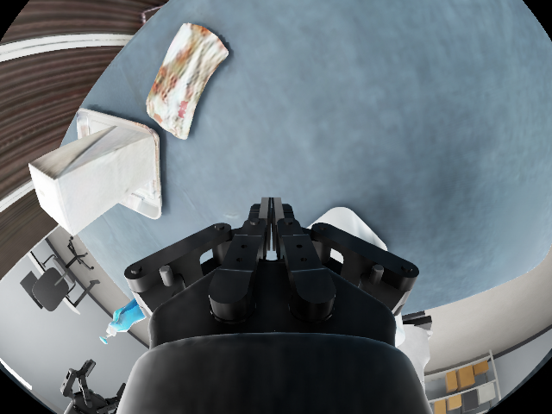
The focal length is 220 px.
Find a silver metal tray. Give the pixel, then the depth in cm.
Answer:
(149, 203), 39.6 cm

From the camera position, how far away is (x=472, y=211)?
9.96 inches

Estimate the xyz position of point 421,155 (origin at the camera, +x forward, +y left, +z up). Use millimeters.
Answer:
(240, -189, 67)

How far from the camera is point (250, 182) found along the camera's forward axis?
12.66 inches

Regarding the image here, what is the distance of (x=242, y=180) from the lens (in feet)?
1.06

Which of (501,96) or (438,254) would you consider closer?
(501,96)

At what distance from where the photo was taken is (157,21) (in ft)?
0.70

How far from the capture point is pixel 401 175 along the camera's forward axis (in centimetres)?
26.1

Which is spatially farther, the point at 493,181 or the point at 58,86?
the point at 58,86

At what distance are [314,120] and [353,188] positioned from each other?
105 millimetres

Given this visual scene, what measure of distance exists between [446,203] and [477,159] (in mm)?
82

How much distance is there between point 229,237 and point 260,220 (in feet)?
0.07

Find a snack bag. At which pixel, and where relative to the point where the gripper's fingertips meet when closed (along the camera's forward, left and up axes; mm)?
[166, 95], offset (87, 141, 152)

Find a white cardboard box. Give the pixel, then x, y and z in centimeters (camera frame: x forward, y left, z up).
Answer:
[120, 163], at (26.0, 22.3, 6.3)

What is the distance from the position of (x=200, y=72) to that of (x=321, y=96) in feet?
0.49

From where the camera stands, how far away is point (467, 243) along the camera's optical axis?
0.28m

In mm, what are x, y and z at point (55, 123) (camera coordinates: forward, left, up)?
(516, 865, 327)

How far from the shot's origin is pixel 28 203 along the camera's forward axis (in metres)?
0.54

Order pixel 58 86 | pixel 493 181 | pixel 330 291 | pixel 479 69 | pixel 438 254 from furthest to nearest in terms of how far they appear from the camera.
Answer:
pixel 58 86 > pixel 438 254 > pixel 493 181 > pixel 479 69 > pixel 330 291

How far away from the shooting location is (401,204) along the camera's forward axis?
0.28 metres
